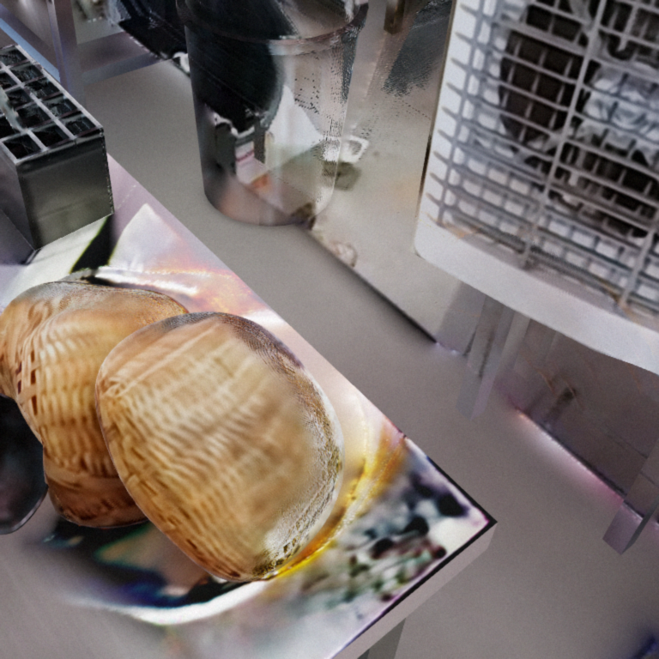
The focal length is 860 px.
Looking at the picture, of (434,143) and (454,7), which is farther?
(434,143)

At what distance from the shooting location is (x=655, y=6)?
0.89m

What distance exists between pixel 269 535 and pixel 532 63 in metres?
0.71

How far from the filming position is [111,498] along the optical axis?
54.6 cm

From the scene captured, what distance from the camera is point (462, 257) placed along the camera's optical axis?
124.5 cm

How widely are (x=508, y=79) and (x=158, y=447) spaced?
718 millimetres

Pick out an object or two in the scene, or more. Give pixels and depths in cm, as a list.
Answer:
- wicker basket (176, 409): 52.2 cm

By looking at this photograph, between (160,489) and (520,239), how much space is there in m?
0.77

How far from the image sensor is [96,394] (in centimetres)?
53.7

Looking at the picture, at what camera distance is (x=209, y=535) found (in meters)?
0.51

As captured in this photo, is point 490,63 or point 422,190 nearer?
point 490,63

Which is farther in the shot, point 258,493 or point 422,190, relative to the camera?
point 422,190

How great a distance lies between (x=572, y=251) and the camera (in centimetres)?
111.9

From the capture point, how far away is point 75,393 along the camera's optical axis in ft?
1.81

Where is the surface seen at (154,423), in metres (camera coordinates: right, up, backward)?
(-0.104, -0.056, -0.514)

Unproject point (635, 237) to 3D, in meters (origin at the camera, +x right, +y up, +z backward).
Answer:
(0.372, 0.112, -1.050)

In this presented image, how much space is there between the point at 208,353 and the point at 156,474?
3.39 inches

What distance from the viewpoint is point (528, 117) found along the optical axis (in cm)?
104.9
